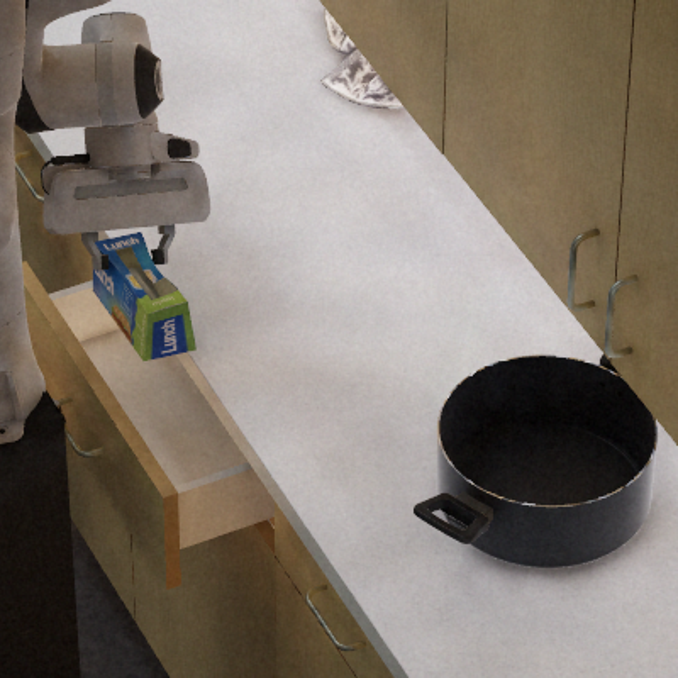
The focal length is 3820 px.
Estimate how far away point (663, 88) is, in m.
3.669
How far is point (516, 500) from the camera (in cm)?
429.6
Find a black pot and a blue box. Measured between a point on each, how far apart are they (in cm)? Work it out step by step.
Black pot: at (566, 448), depth: about 435.6 cm
Blue box: at (143, 287), depth: about 451.7 cm
Offset in the image plane: about 51.7 cm
Depth offset = 451.7 - 435.6 = 16.1 cm
Straight-line distance = sqrt(offset in the image plane^2 + depth offset^2) = sqrt(51.7^2 + 16.1^2) = 54.1 cm
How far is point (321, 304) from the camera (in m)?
4.558
